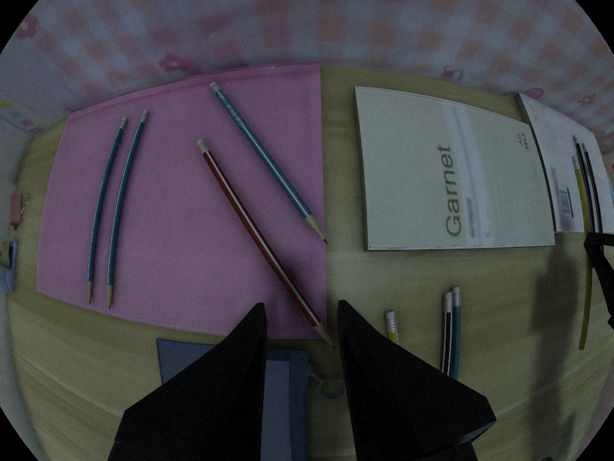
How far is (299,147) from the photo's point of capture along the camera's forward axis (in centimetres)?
17.8

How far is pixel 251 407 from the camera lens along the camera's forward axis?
0.07 metres

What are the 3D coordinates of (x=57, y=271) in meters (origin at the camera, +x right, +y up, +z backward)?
(-0.270, -0.044, -0.161)

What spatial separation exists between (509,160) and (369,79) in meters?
0.15

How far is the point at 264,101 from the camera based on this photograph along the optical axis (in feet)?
0.61

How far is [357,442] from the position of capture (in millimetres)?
66

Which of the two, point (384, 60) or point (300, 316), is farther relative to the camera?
point (384, 60)

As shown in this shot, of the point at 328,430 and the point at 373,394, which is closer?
the point at 373,394

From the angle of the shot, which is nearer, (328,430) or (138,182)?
(328,430)

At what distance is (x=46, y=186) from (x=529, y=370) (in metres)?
0.60

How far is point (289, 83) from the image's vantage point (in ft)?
0.62

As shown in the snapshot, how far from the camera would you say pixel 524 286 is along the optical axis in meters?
0.16

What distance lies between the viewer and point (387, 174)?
0.16m

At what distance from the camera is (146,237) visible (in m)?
0.17

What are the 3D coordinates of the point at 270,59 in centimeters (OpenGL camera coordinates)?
(-3.5, 16.7, -19.6)

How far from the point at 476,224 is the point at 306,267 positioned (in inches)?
5.28

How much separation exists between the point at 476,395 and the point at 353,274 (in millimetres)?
131
